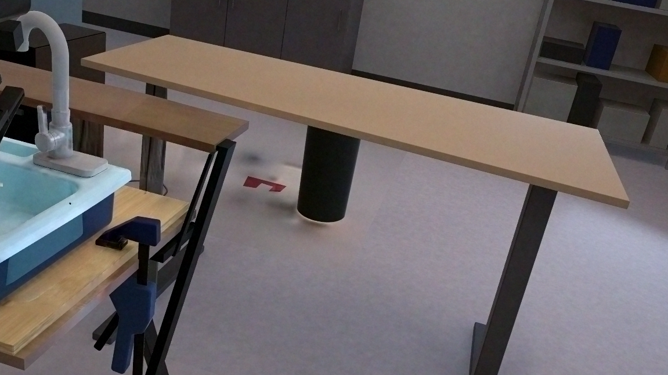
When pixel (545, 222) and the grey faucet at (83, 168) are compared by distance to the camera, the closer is the grey faucet at (83, 168).
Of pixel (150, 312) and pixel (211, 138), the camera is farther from pixel (211, 138).
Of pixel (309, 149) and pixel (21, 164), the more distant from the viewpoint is pixel (309, 149).
